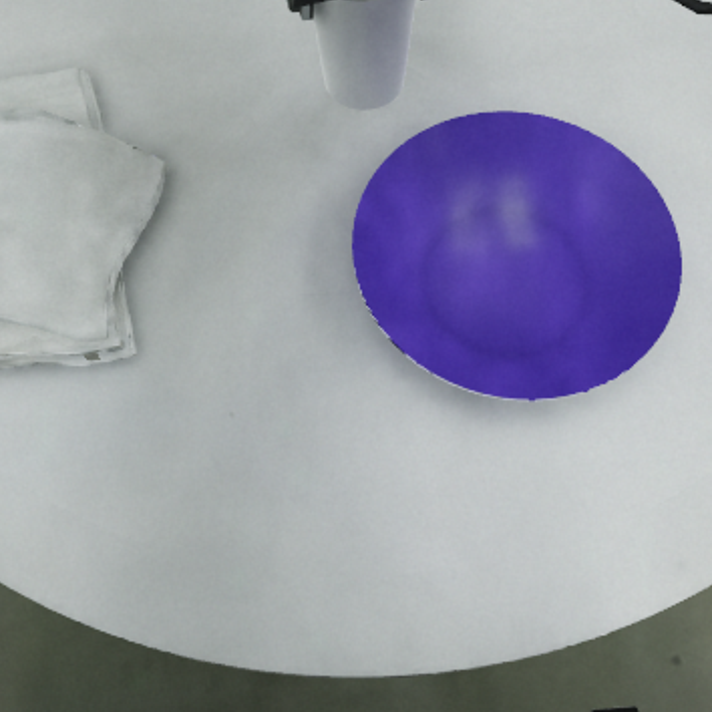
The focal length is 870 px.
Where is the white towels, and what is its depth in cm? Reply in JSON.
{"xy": [77, 103], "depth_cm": 63.5}
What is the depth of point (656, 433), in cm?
53.0
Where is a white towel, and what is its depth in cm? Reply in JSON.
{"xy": [31, 226], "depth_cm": 57.1}
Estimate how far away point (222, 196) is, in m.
0.614
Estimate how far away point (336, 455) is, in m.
0.526
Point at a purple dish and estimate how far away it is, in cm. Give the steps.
Location: (534, 254)
Opposite edges: (352, 255), (681, 255)
Span in the image = 681 - 352 = 329 px
True span ~ 20.2 cm
Depth = focal length * true span / span in the image = 870 * 20.2 / 329 = 53.4 cm
